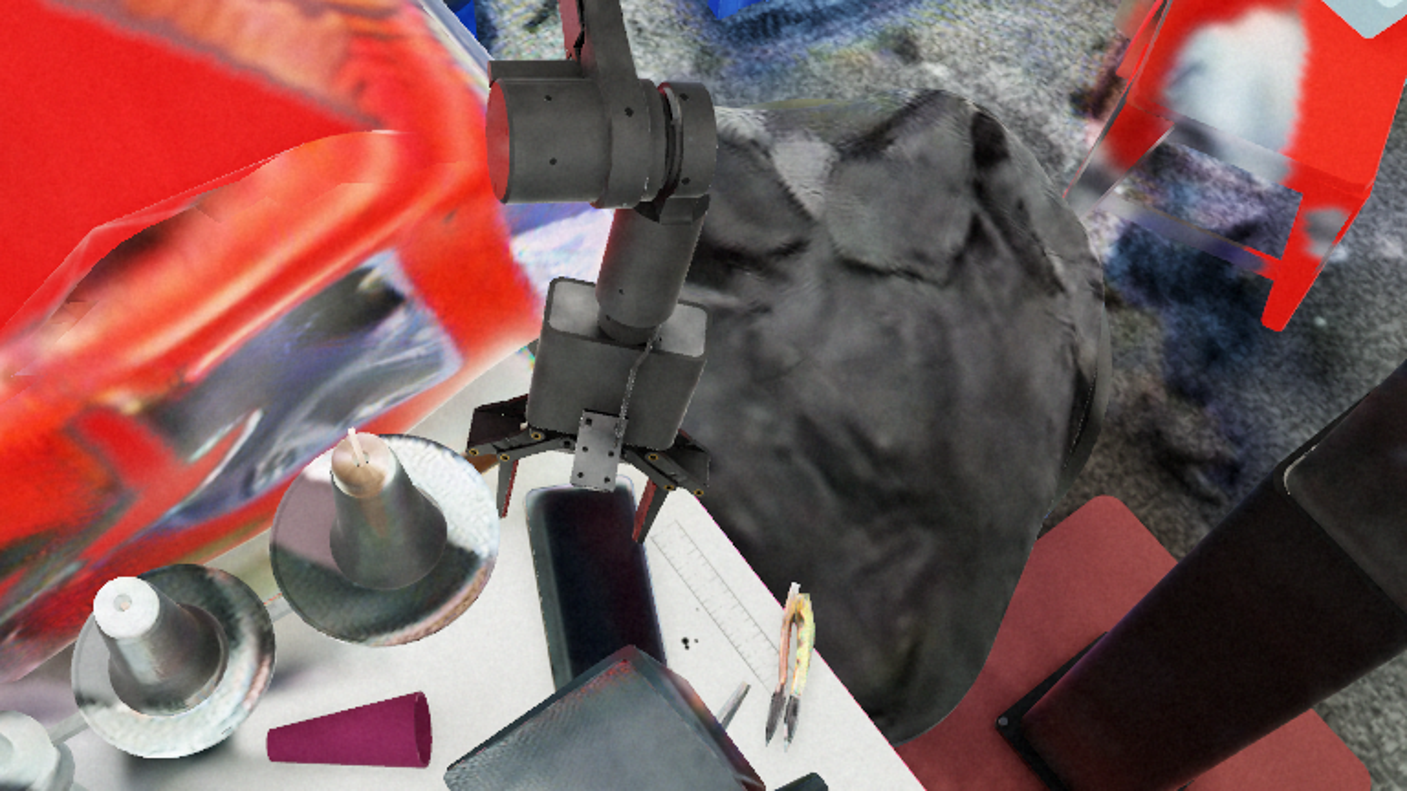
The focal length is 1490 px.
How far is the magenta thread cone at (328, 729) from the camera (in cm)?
95.7
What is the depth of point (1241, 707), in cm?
130.7
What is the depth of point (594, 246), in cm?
100.7
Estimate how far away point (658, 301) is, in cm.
80.8
